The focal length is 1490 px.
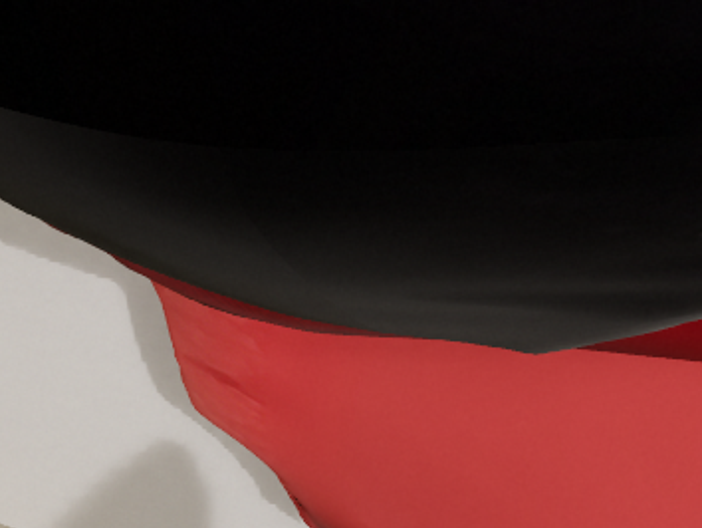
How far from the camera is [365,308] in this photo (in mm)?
185

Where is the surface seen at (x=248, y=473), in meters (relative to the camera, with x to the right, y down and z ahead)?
(-0.022, 0.046, 0.329)

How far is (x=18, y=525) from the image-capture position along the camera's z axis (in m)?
0.386

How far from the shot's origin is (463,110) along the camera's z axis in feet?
0.448

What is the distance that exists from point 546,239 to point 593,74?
0.084 ft

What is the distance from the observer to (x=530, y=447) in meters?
0.233

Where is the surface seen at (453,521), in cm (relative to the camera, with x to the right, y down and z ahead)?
(1.8, 4.5, 26.1)

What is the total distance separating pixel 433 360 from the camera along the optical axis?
22.6 centimetres

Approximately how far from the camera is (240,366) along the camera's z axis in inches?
9.99

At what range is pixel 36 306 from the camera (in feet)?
1.023

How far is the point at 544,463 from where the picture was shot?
23.5 centimetres

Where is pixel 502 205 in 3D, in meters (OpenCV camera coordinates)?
(0.015, -0.006, 0.147)

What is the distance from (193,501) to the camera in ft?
1.137
